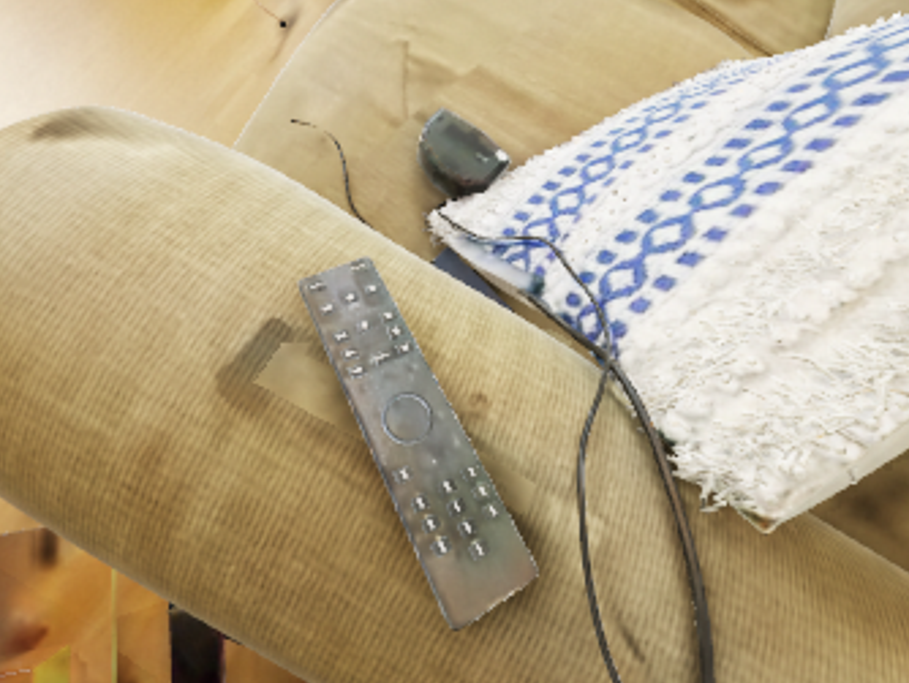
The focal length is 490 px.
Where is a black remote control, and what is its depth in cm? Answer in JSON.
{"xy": [368, 346], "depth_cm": 23.8}
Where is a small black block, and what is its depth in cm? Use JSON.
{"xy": [455, 159], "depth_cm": 48.5}
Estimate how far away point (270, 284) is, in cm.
26.6
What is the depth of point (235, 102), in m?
1.127
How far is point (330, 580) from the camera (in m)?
0.231
